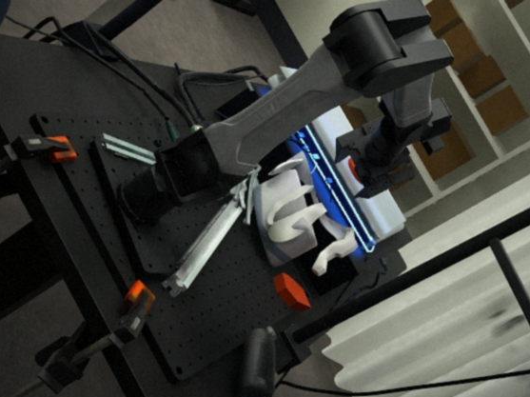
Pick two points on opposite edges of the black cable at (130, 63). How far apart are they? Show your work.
Physical span ≈ 23.5 cm
Edges: (86, 22), (194, 124)
Span in the image = √((194 − 86)² + (124 − 22)²) = 149 px
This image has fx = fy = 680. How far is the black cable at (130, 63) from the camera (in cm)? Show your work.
Depth = focal length × physical span ÷ span in the image = 680 × 23.5 ÷ 149 = 107.2 cm
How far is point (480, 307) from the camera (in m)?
2.50
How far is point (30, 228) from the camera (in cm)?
91.4
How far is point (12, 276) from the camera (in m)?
0.93
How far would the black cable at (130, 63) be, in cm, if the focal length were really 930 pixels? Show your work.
Depth = focal length × physical span ÷ span in the image = 930 × 23.5 ÷ 149 = 146.7 cm
